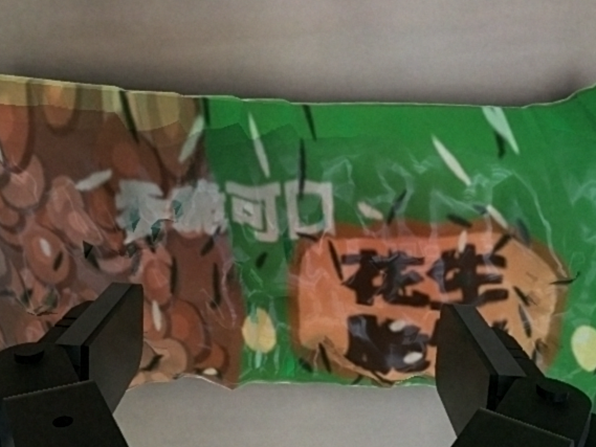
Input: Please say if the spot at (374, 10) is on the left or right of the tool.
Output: right
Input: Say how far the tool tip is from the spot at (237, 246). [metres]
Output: 0.038 metres
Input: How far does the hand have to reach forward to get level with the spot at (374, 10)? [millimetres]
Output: 64 millimetres
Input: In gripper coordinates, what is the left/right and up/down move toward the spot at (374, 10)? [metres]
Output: right 0.026 metres, up 0.083 metres
